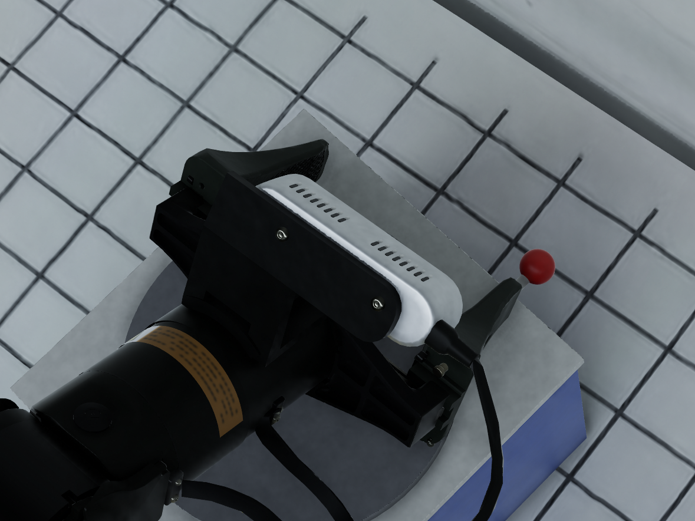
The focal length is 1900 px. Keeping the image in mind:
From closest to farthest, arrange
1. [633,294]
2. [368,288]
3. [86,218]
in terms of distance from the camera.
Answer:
[368,288]
[633,294]
[86,218]

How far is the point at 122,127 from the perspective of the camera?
1.02 meters

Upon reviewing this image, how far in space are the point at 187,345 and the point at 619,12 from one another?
30.8cm

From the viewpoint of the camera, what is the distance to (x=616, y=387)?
928mm

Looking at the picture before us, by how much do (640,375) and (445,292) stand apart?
276 mm

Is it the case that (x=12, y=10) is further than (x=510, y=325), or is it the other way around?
(x=12, y=10)

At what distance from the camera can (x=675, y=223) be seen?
953mm

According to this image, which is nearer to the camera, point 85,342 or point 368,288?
point 368,288

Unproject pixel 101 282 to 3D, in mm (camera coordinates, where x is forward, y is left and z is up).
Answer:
(990, 128, -12)

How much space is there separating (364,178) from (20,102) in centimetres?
26.1

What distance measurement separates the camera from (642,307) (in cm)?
94.0

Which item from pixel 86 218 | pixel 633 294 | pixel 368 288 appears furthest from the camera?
pixel 86 218

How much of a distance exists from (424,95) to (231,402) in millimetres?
331

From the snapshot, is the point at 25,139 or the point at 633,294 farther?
the point at 25,139

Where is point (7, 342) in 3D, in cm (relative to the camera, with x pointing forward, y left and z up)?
(98.7, 17.6, -4.3)

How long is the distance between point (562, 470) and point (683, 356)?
0.08 meters

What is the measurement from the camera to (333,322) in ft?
2.45

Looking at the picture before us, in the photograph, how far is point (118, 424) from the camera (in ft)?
2.23

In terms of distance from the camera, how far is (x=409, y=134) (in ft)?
3.26

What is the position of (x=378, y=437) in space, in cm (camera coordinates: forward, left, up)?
(80.7, -1.3, -7.5)

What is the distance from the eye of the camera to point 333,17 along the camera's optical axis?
3.355 ft

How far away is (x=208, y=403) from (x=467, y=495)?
0.551ft

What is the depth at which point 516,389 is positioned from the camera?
2.665 feet
